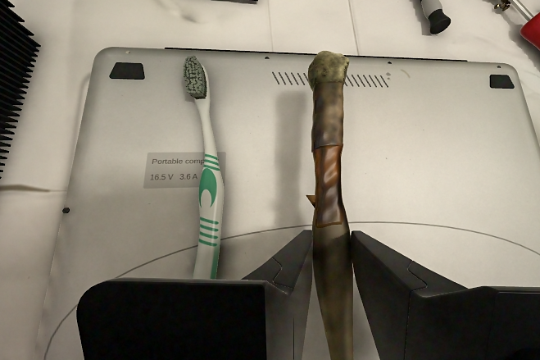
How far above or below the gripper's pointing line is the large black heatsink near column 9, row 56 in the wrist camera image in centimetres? up 10cm
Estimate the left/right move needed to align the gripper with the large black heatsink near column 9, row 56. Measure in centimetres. left 20cm
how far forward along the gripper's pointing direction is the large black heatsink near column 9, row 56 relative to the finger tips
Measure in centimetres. 6cm
